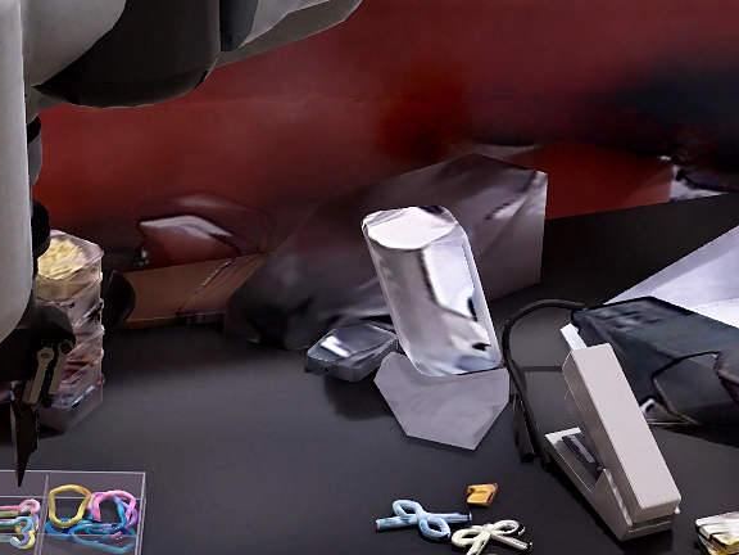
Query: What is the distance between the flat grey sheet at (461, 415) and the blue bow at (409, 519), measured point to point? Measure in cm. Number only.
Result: 13
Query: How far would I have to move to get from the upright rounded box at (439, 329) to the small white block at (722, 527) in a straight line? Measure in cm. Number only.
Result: 26
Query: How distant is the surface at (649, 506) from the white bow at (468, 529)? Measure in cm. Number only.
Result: 13
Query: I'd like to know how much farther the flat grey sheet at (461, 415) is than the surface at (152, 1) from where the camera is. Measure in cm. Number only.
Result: 67
